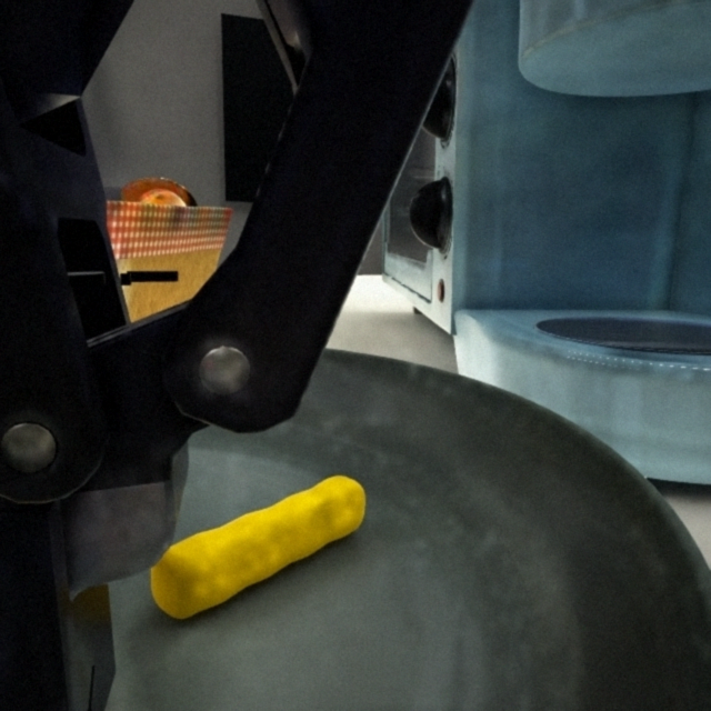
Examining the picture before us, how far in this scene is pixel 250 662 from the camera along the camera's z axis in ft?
0.34

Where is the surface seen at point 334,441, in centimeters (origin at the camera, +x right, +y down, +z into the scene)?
(-0.7, 2.8, 19.8)

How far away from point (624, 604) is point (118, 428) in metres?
0.07

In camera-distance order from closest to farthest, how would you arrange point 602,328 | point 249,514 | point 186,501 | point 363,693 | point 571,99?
point 363,693, point 249,514, point 186,501, point 602,328, point 571,99

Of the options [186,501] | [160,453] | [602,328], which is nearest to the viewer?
[160,453]

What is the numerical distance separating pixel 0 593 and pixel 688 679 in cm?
7.1

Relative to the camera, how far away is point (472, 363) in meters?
0.27

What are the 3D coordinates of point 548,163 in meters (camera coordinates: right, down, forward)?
(0.090, -0.090, 0.282)

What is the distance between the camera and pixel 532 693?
0.09 metres

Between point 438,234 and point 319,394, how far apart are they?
5.22 inches

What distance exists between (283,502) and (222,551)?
0.069ft

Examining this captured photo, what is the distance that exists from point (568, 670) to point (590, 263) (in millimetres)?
240

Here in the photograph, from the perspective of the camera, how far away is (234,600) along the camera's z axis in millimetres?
120

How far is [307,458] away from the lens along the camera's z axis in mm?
194

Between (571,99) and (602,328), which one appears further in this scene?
(571,99)

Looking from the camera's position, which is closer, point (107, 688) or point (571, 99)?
point (107, 688)

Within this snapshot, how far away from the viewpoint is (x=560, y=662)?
0.298 ft

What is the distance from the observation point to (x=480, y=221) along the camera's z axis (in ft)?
0.94

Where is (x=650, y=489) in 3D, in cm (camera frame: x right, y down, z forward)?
(4.8, 2.2, 9.9)

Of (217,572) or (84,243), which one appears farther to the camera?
(217,572)

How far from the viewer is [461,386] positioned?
176 millimetres

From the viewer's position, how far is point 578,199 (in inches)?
11.27
